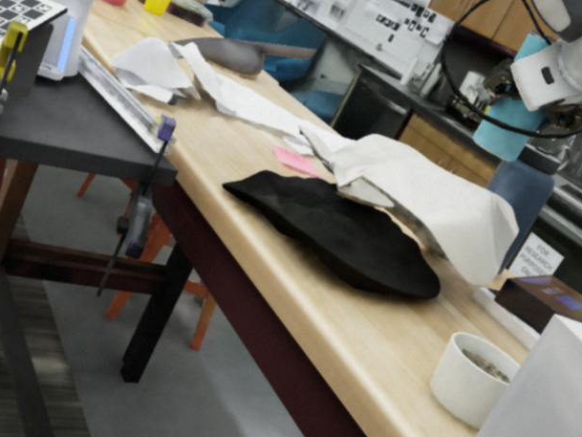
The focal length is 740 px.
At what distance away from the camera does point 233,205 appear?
0.95 m

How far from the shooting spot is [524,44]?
41.65 inches

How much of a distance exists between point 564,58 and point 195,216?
514 mm

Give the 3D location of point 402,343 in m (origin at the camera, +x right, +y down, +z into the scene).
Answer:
(0.121, 0.135, 0.804)

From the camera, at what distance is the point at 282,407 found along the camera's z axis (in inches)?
98.25

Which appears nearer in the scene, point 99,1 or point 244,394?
point 99,1

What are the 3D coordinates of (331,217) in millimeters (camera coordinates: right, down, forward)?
(46, -1, 852)

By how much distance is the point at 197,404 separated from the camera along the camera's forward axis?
2.29 meters

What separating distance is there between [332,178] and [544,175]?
1.178 feet

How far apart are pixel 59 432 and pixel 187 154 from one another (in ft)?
3.80

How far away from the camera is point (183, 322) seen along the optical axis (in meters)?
2.68

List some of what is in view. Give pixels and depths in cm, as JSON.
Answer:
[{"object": "black cloth", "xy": [315, 213], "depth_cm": 84.8}, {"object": "white linen", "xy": [149, 62], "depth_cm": 123.7}, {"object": "grey dustpan", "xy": [213, 52], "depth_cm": 178.3}, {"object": "off-white cloth", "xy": [410, 194], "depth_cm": 87.3}]

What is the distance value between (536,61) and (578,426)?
495 mm

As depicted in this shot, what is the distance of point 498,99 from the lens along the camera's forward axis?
1.06m

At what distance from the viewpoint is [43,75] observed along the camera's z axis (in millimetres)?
996

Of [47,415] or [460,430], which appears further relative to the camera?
[47,415]

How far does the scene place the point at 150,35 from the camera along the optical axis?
1760 millimetres

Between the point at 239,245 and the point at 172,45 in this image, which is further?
the point at 172,45
